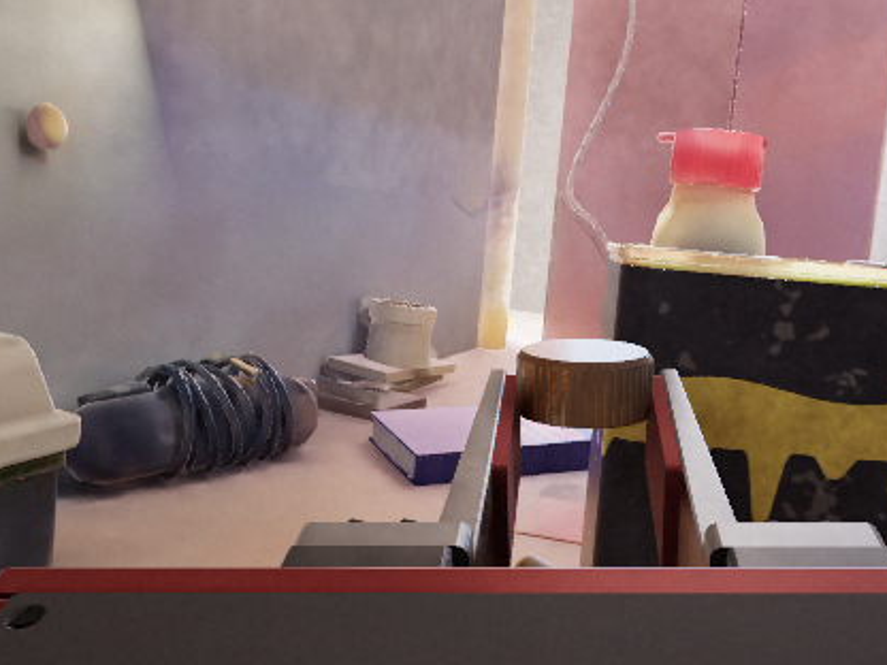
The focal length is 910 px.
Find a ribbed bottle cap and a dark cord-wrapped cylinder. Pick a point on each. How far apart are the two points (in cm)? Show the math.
Ribbed bottle cap: at (589, 401), depth: about 18.5 cm
Dark cord-wrapped cylinder: at (139, 440), depth: about 69.3 cm
Offset across the image: about 34.4 cm
Depth offset = 69.3 - 18.5 = 50.8 cm
Total distance = sqrt(offset across the image^2 + depth offset^2) = sqrt(34.4^2 + 50.8^2) = 61.4 cm
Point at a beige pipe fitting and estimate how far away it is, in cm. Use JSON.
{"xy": [389, 335], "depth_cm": 107.0}
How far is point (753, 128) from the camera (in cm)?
139.7
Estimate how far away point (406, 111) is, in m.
1.143
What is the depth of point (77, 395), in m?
0.734
